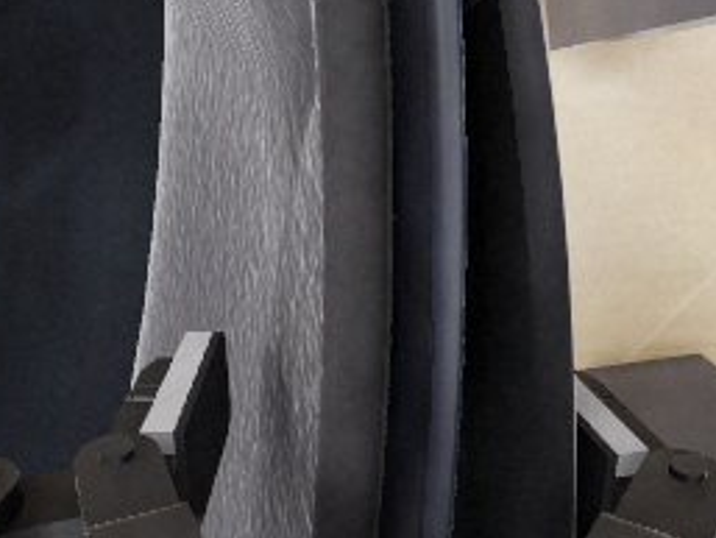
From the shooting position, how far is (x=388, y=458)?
13.2 cm

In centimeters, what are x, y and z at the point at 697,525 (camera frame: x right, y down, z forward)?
(4.3, 3.2, 10.4)

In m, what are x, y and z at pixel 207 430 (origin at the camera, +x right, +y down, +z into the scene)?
(-0.026, 0.028, 0.144)

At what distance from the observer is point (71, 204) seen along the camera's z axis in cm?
45.3

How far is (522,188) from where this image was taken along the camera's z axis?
111mm

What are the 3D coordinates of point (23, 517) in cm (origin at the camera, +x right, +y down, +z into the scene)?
(-4.6, 3.4, 11.4)

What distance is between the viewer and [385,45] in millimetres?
115

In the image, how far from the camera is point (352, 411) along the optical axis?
0.125m

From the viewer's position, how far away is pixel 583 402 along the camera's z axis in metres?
0.133

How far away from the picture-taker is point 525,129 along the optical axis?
109 millimetres

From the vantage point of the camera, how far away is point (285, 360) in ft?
0.534

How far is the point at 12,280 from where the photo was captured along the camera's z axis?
1.510ft
